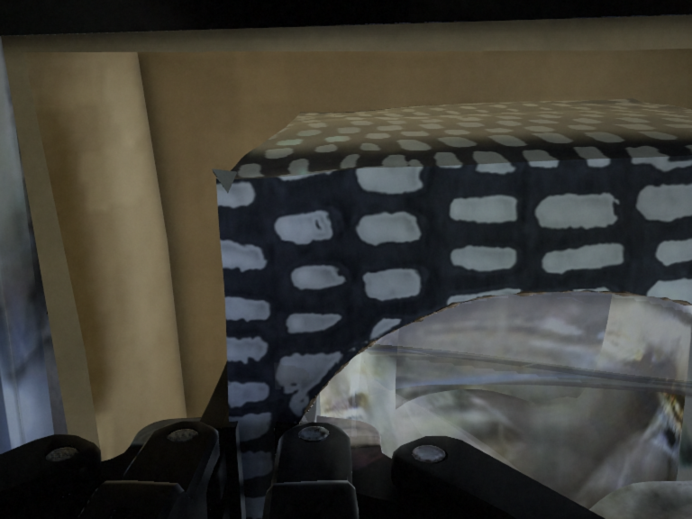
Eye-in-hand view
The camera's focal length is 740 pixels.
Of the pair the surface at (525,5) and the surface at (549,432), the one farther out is the surface at (525,5).
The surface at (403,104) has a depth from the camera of 0.365 m.
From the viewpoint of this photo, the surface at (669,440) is 0.180 m away.
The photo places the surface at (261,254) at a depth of 0.125 m.
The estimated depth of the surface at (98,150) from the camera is 0.292 m.
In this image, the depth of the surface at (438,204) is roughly 0.121 m.
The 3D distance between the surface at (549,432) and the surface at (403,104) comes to 0.238 m.
